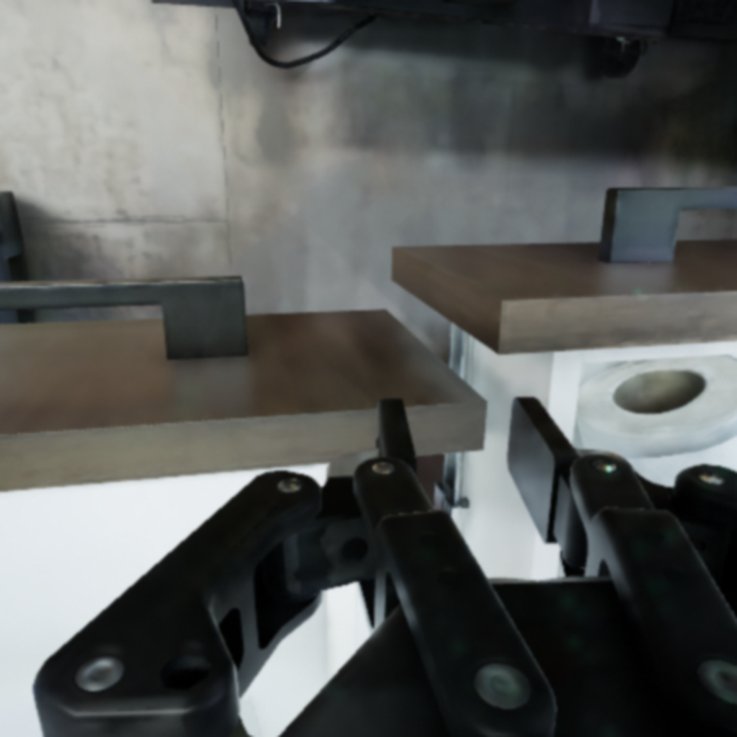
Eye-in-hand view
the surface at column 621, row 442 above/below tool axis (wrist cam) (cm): 5.7 down
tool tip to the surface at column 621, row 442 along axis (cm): 10.4
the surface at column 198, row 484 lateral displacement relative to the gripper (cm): 10.7 left
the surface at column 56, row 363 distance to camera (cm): 26.0
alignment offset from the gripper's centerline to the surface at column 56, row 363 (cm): 15.0 left, 1.3 down
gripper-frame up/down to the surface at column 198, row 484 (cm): 9.4 down
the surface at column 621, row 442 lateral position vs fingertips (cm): 10.0 right
